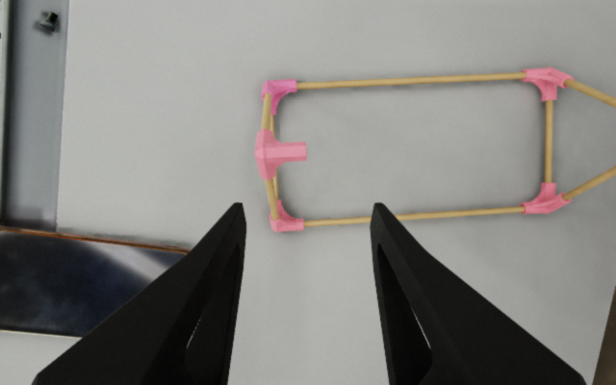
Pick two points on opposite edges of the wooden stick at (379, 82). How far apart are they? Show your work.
True size ~ 17.1 cm
Edge pixels: (296, 86), (526, 75)
Size in the image = sqrt((526 - 296)**2 + (86 - 75)**2) = 230 px
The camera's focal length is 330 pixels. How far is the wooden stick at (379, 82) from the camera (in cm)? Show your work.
Distance from the camera = focal length * true size / size in the image = 330 * 17.1 / 230 = 24.5 cm
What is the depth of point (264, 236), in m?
0.253
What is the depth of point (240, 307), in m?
0.258
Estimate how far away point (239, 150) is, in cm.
24.5
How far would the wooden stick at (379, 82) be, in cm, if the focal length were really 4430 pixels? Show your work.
Distance from the camera = focal length * true size / size in the image = 4430 * 17.1 / 230 = 329.4 cm
